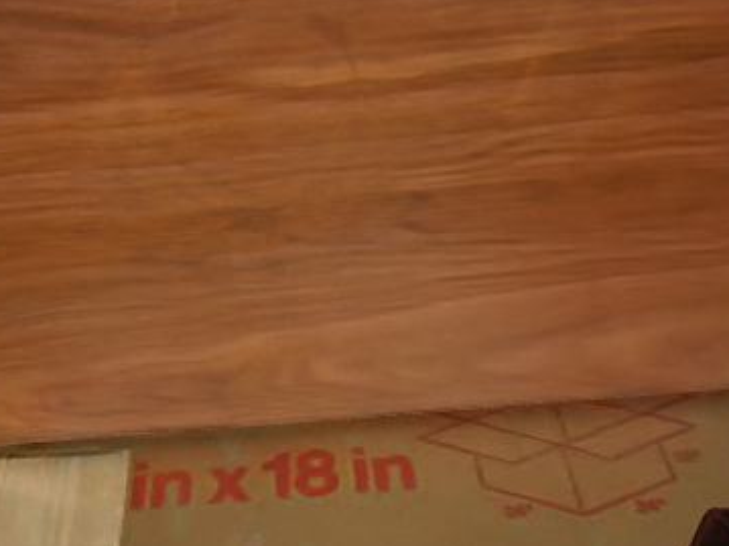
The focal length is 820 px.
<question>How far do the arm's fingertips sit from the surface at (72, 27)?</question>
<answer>The surface at (72, 27) is 10.8 inches away.</answer>
